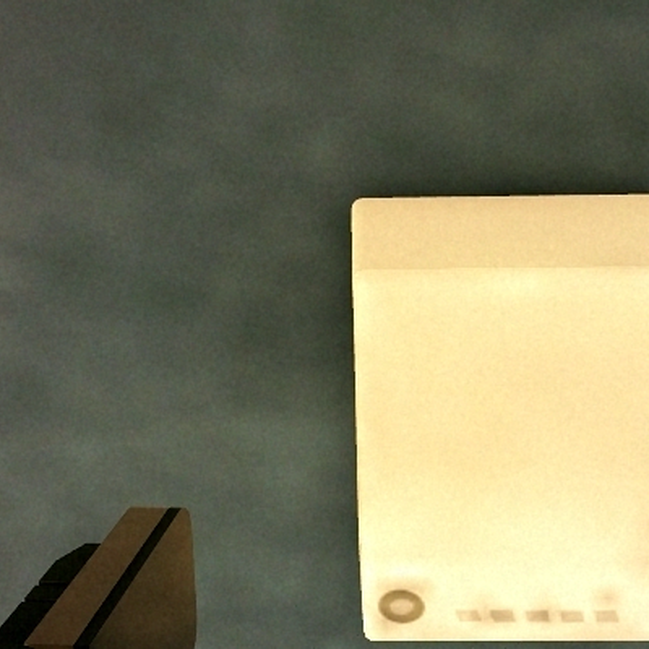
Input: How far is the small white box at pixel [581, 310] from the end of the gripper fingers?
(A) 0.038 m
(B) 0.024 m
Output: (A) 0.038 m
Input: I need to point straight at pixel [631, 646]. How much left/right, how much up/down?
(A) left 0.025 m and up 0.051 m
(B) right 0.025 m and up 0.051 m
(C) right 0.025 m and down 0.051 m
(D) left 0.025 m and down 0.051 m
Output: (C) right 0.025 m and down 0.051 m
Input: Estimate how far from the lens pixel [18, 163] is.
(A) 0.188 m
(B) 0.266 m
(C) 0.529 m
(D) 0.375 m
Output: (A) 0.188 m
